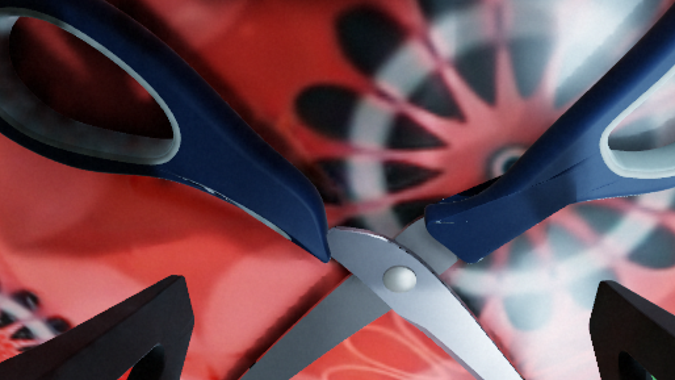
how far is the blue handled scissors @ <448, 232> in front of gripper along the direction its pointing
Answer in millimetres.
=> 12 mm
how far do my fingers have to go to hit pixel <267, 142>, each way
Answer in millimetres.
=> 29 mm to the left, then 29 mm up, then 20 mm forward
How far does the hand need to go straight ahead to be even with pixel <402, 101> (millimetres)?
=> 22 mm
